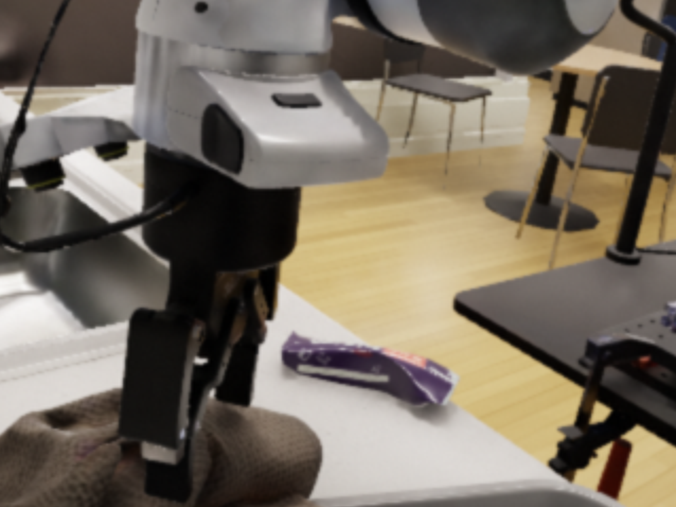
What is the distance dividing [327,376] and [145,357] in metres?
0.334

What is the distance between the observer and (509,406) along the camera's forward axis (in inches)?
92.35

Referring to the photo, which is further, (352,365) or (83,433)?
(352,365)

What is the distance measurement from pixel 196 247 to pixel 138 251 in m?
0.534

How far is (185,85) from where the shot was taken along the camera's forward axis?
1.146ft

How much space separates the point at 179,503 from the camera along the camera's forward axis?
1.434 feet

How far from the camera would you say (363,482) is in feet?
1.900

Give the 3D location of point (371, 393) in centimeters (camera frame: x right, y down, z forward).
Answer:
(2.7, 11.0, 68.4)

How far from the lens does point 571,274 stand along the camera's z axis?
1.089 meters

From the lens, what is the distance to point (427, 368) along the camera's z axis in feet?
2.233

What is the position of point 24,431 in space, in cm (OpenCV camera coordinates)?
(-17.3, 9.8, 48.6)

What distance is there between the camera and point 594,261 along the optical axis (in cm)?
114.3

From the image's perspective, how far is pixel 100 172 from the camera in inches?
42.77

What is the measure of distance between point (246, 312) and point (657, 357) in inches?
20.02

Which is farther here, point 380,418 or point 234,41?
point 380,418

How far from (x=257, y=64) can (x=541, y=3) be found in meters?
0.117

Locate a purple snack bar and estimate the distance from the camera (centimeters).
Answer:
(321,361), 69.0 centimeters

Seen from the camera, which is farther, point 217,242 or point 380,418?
point 380,418
